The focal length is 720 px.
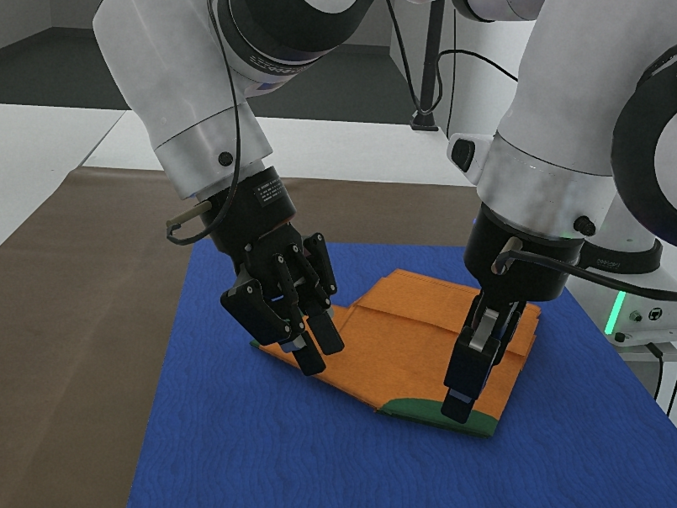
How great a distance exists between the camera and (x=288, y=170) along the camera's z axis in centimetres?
147.0

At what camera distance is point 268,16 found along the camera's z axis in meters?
0.518

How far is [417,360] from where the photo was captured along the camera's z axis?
26.25 inches

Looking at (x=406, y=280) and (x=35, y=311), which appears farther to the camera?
(x=35, y=311)

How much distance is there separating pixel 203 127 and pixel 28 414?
36.7 cm

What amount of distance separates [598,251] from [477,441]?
0.592m

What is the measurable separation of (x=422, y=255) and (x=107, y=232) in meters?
0.515

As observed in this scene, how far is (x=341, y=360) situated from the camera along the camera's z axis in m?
0.665

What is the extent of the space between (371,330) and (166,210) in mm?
631

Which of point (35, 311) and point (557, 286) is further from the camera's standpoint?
point (35, 311)

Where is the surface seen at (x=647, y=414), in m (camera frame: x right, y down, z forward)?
(0.273, 0.141, 0.646)

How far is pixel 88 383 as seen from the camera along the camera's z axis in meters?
0.771

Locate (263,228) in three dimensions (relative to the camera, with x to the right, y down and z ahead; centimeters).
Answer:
(-6.0, -2.1, 57.5)

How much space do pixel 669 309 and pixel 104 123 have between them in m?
1.274

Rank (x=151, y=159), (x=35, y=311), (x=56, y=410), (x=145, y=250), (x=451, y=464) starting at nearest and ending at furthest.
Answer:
(x=451, y=464) → (x=56, y=410) → (x=35, y=311) → (x=145, y=250) → (x=151, y=159)

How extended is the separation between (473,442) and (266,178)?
27.3 cm

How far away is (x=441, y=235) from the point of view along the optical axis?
3.967ft

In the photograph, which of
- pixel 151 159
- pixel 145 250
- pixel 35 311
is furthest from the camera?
pixel 151 159

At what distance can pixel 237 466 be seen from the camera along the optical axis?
21.58 inches

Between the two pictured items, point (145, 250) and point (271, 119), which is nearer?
point (145, 250)

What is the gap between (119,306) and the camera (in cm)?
92.2

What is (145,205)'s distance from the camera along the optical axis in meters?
1.238

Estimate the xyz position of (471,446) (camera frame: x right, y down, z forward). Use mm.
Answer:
(107, 155, 589)
